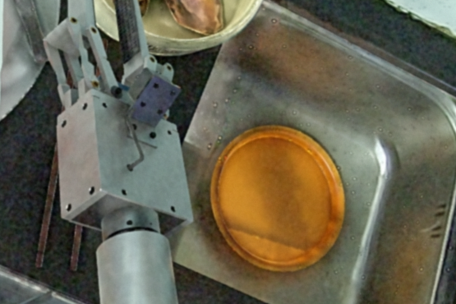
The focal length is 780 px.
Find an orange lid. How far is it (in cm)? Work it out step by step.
Position in the image: (286, 198)
Opposite edges: (244, 132), (310, 265)
Span in pixels = √((310 − 244)² + (265 − 132)²) = 148 px
Physical span ≈ 19.8 cm
Distance = focal length × physical span / span in pixels = 780 × 19.8 / 148 = 104.4 cm
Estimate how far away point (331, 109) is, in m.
1.110
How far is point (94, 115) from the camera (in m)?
0.515
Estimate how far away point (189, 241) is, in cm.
101.1
